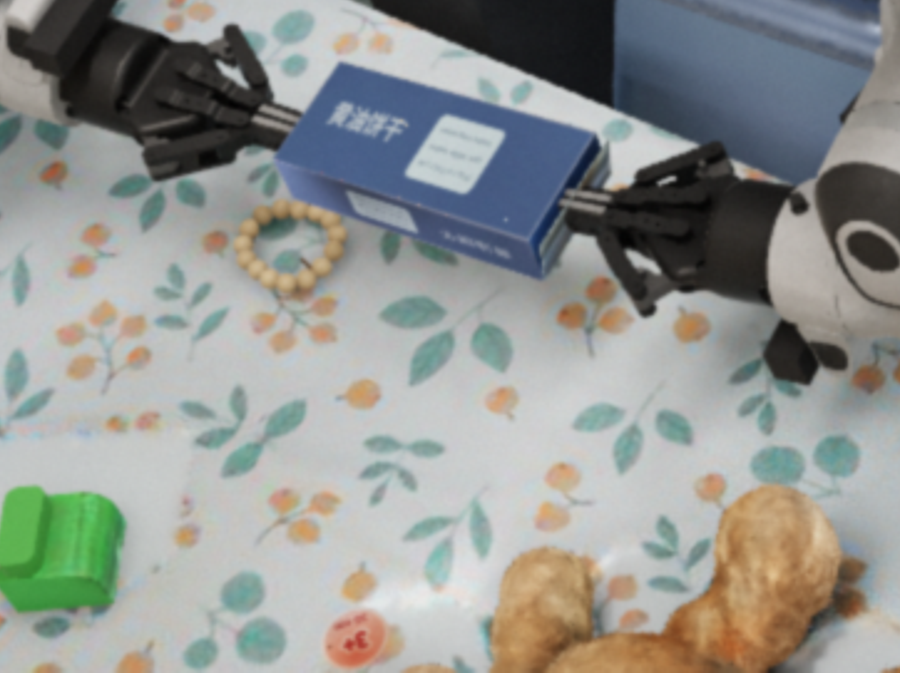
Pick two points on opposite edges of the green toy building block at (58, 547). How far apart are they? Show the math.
Real span ~ 7.6 cm
Opposite edges: (50, 610), (66, 494)
Span in the image = sqrt((66 - 50)**2 + (610 - 494)**2) = 117 px
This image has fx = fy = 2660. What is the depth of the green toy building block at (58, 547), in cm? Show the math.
Distance from the camera = focal length * real span / span in the image = 2660 * 7.6 / 117 = 172.8 cm
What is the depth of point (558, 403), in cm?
175.8
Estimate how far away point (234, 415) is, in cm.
181.3
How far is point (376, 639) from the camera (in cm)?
159.5
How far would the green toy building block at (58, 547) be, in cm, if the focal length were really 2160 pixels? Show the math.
Distance from the camera = focal length * real span / span in the image = 2160 * 7.6 / 117 = 140.3 cm
